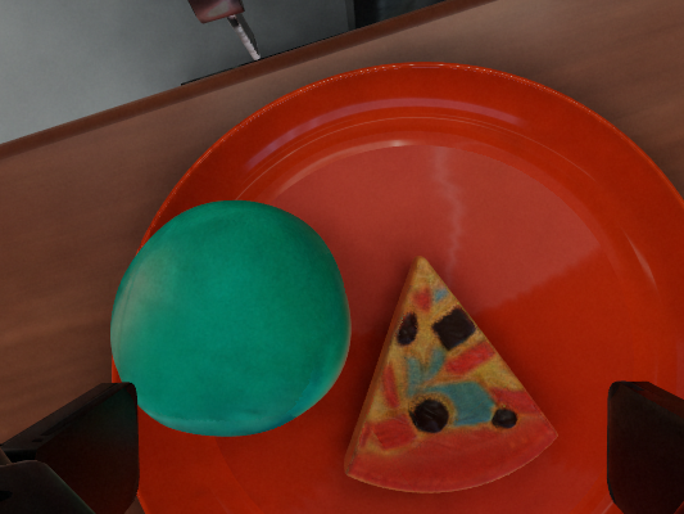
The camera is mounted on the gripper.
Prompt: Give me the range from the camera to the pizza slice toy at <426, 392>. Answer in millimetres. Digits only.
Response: 189

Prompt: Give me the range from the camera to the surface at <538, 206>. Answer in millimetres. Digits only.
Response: 205

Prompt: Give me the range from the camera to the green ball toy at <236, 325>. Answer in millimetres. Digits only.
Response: 151

